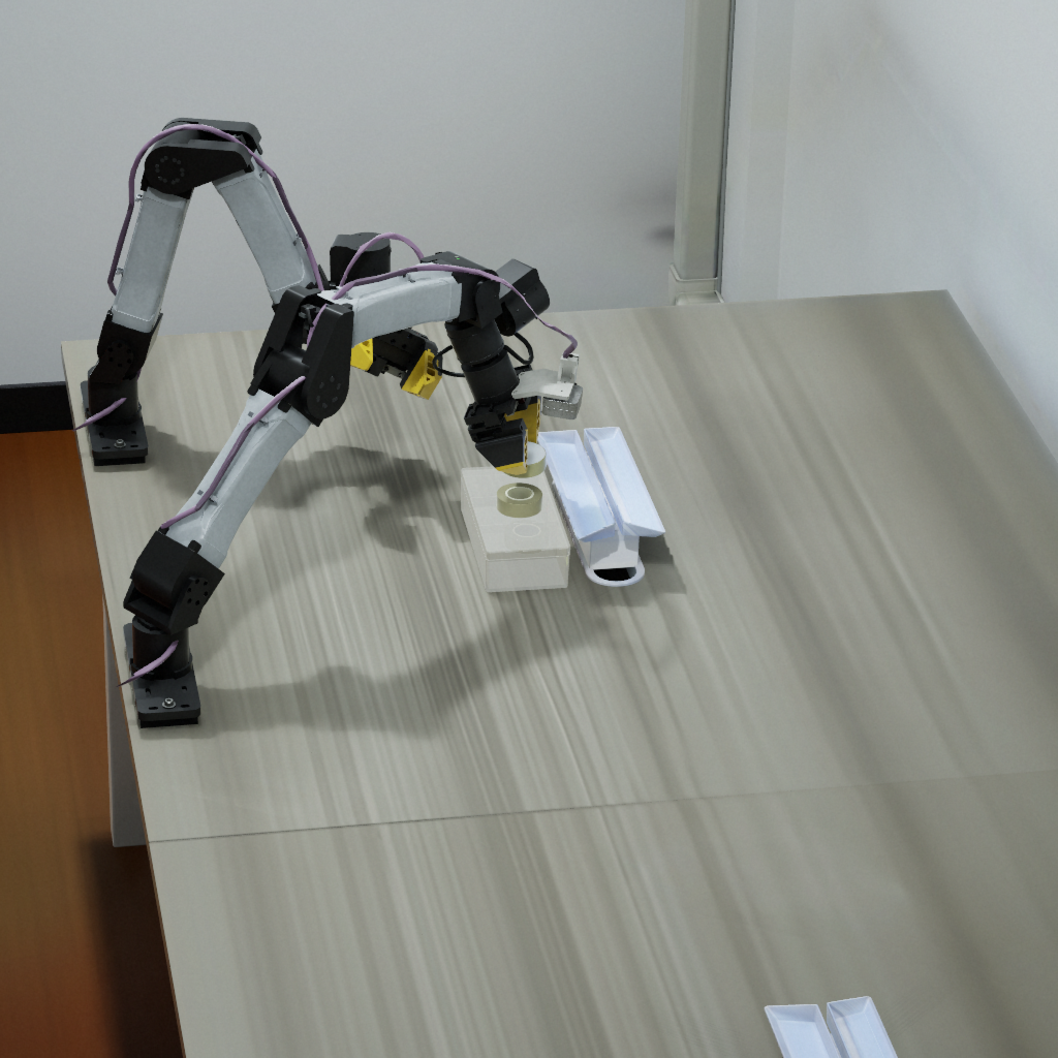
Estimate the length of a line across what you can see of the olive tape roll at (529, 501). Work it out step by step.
True span ≈ 5.5 cm
Opposite edges: (495, 500), (542, 500)
Span in pixels = 542 - 495 = 47 px
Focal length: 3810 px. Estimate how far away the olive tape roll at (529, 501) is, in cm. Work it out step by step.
Distance from the camera = focal length * true span / span in pixels = 3810 * 5.5 / 47 = 445.9 cm
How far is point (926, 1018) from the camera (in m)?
3.741
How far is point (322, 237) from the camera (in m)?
6.331
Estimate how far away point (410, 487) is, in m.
4.682
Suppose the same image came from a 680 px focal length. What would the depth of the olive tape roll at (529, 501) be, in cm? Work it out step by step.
Distance from the camera = focal length * true span / span in pixels = 680 * 5.5 / 47 = 79.6 cm
